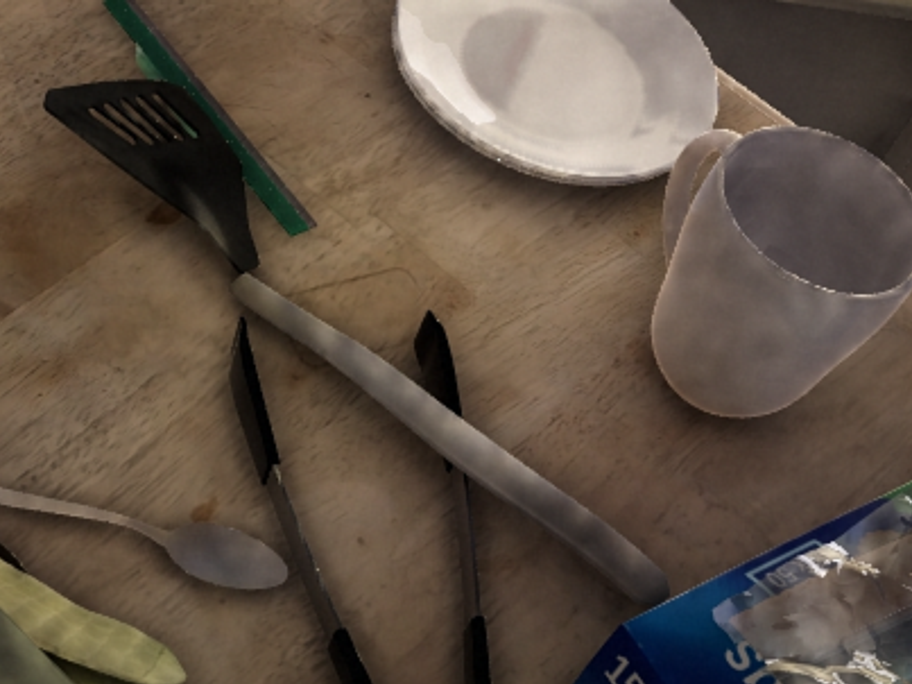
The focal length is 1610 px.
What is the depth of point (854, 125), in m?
1.161
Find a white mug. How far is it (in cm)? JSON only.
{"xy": [777, 202], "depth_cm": 71.4}
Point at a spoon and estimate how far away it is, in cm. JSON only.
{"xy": [241, 553], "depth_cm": 63.9}
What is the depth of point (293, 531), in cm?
63.4
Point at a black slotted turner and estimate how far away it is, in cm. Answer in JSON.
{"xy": [213, 202], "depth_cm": 71.5}
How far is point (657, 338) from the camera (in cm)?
71.7
